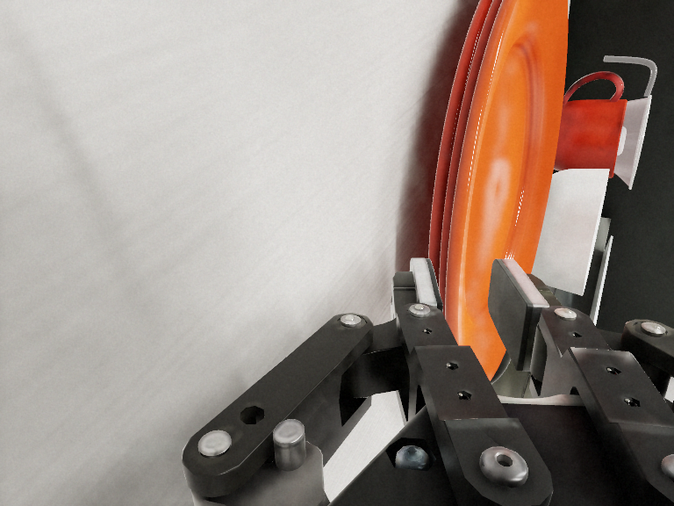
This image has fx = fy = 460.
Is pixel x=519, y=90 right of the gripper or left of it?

Right.

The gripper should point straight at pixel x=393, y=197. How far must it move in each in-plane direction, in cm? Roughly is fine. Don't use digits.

Two centimetres to the left and two centimetres up.

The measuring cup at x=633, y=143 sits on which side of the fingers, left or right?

Right.

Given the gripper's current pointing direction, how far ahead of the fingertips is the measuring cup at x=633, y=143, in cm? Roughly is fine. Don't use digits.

Thirty-four centimetres.

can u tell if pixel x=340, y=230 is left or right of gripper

Left.

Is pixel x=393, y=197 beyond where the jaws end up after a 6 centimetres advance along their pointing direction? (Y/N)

N.

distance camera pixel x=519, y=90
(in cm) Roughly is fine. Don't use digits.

Thirty-one centimetres.

